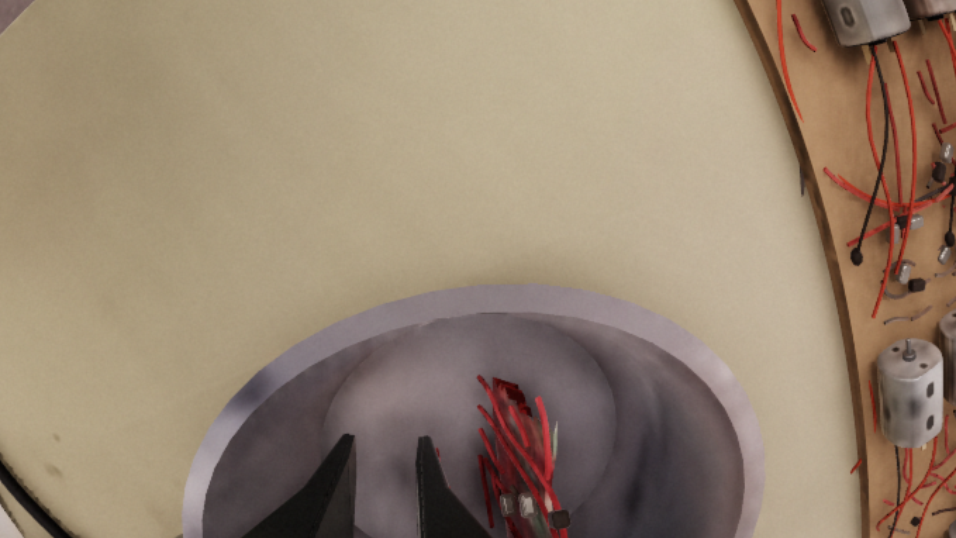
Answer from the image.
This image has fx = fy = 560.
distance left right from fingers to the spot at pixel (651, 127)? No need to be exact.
Right 7 centimetres.
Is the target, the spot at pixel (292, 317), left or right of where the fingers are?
Left.
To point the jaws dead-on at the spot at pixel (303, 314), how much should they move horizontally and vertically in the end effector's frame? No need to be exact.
Left 2 centimetres, up 4 centimetres.
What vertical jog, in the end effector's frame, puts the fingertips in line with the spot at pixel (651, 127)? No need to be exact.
Up 9 centimetres.
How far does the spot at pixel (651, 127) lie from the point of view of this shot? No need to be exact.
About 13 centimetres.
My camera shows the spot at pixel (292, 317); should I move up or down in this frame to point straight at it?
Up.
